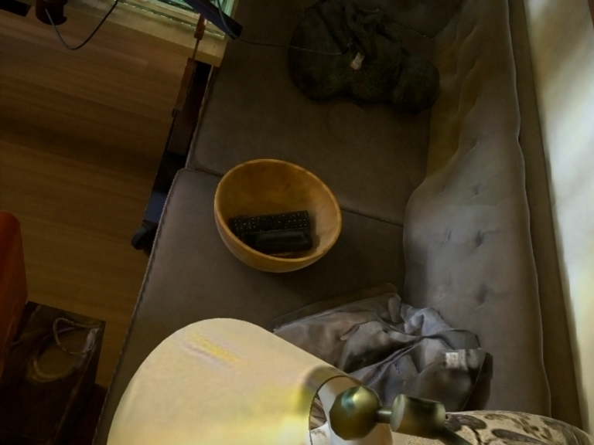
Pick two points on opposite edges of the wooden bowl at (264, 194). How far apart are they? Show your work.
Physical size ~ 28.1 cm
Opposite edges: (215, 215), (341, 215)
Apparent size = 341 - 215 = 126 px
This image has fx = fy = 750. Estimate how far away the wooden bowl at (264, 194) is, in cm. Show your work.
Distance from the camera = focal length * physical size / apparent size = 750 * 28.1 / 126 = 167.3 cm
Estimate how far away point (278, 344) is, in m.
0.789
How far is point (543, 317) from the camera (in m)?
1.548
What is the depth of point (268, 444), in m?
0.651
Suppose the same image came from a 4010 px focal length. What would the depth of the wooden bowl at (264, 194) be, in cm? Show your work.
Distance from the camera = focal length * physical size / apparent size = 4010 * 28.1 / 126 = 894.3 cm
